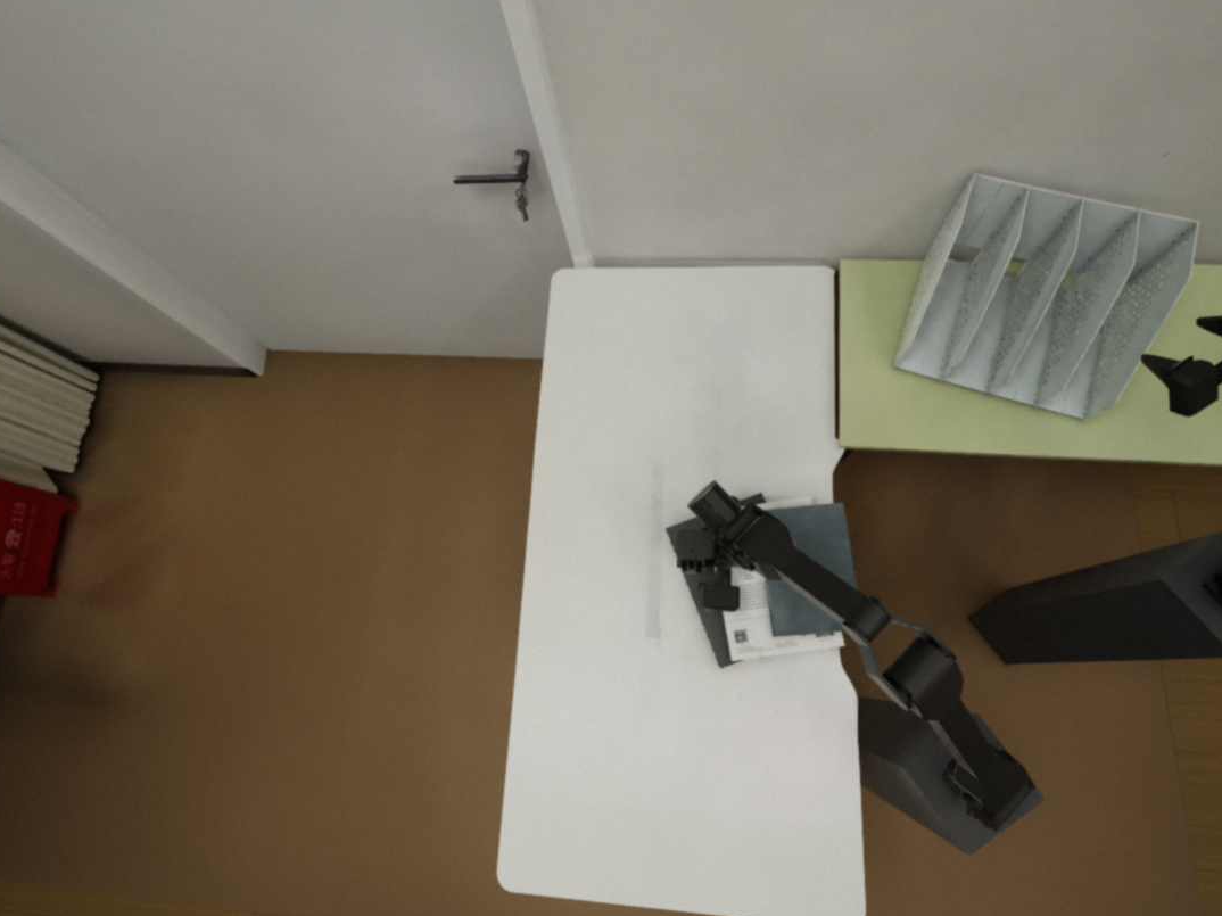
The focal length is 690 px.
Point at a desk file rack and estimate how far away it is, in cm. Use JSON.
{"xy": [1006, 321], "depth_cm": 126.4}
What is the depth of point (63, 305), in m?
1.921
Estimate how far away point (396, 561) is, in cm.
204.6
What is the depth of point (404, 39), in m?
1.079
